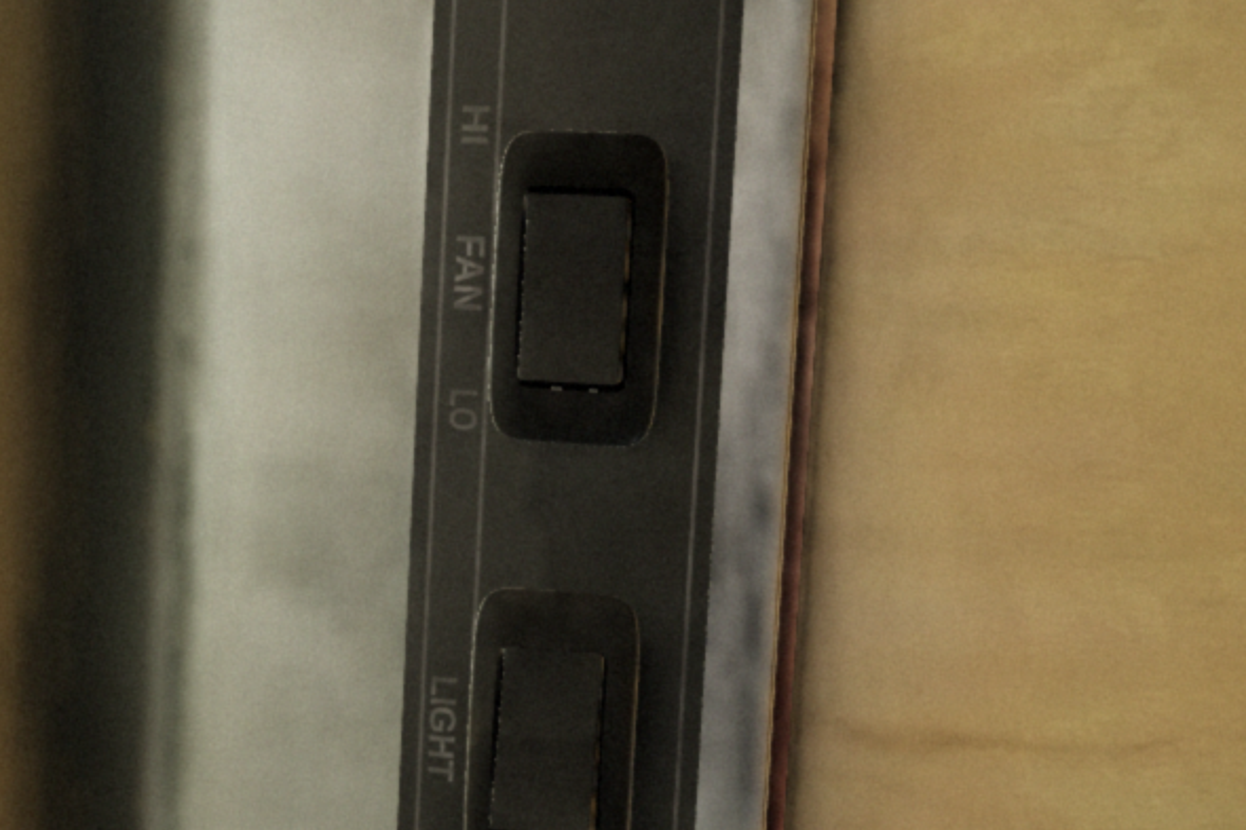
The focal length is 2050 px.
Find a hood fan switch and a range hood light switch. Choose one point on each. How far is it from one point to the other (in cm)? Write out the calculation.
Hood fan switch: at (592, 273), depth ≈ 19.7 cm
Range hood light switch: at (537, 693), depth ≈ 20.2 cm
Offset in the image plane ≈ 4.1 cm
Depth offset = 20.2 − 19.7 = 0.5 cm
Total distance = √(offset in the image plane² + depth offset²) = √(4.1² + 0.5²) = 4.1 cm
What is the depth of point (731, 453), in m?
0.200
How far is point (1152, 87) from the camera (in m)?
0.195
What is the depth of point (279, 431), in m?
0.209
